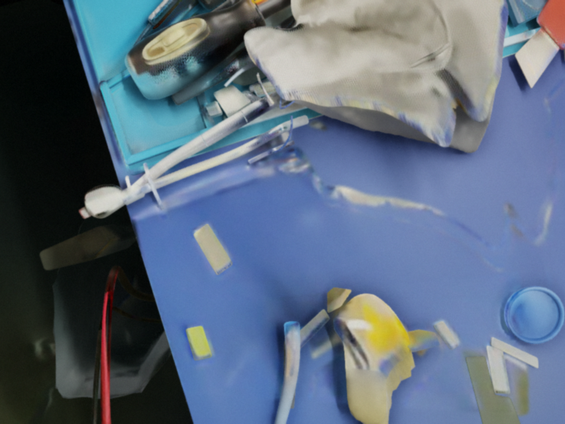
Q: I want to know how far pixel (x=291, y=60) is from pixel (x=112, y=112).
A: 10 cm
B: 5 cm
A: A
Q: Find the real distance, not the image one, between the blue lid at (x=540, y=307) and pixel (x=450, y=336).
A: 5 cm
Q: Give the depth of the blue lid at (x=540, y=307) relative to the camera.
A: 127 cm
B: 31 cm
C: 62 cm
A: B
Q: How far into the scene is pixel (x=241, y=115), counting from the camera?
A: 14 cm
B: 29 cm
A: B
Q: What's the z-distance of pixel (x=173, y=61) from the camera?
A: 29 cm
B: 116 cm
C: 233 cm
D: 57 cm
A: A
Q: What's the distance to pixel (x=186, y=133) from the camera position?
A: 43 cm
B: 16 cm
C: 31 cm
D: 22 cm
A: C
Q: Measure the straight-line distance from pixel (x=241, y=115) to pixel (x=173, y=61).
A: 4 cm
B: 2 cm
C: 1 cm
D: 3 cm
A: A
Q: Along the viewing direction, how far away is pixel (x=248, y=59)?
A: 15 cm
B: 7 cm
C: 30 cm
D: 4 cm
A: C
